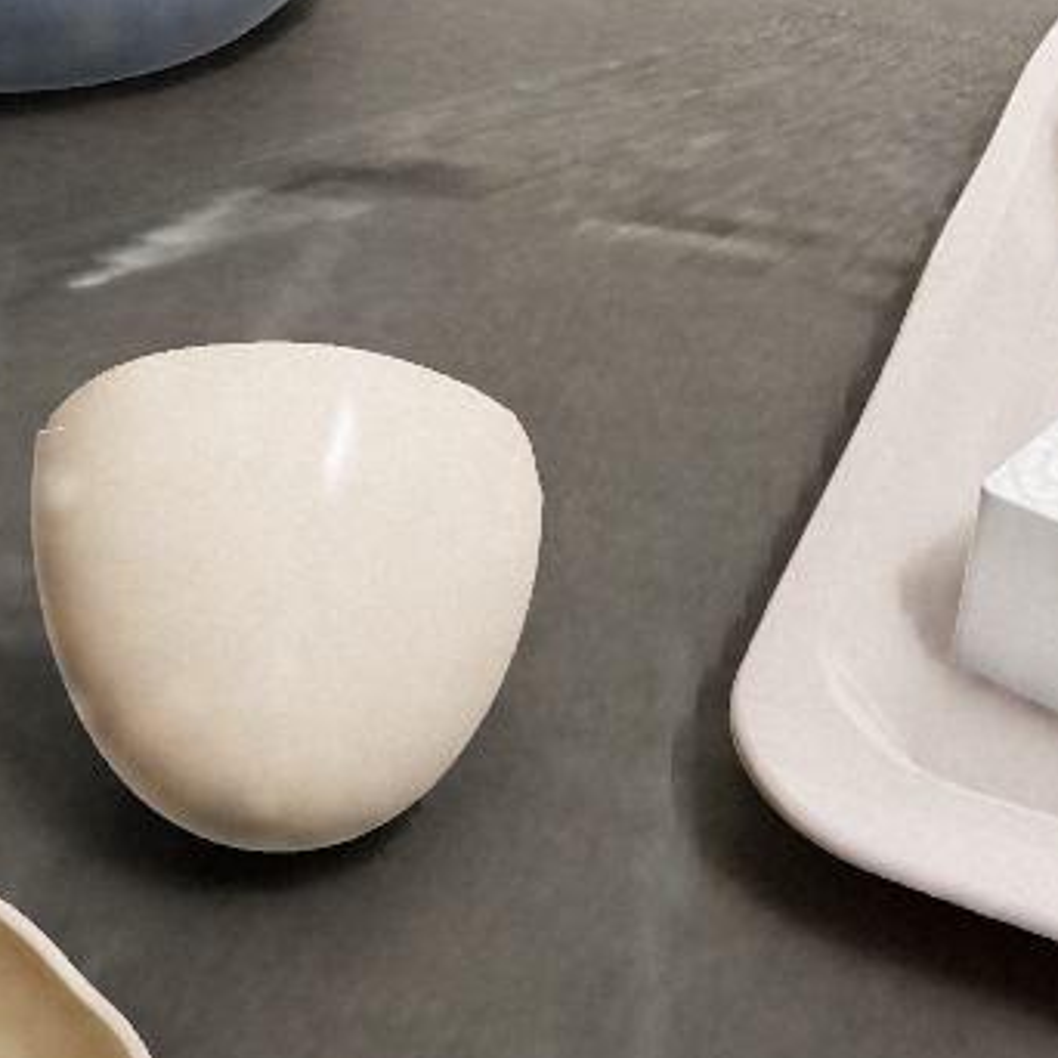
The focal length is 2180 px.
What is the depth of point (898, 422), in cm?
22.3
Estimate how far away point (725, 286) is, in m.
0.270
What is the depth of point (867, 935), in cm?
18.2
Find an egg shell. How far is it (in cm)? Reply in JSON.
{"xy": [245, 614], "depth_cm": 16.3}
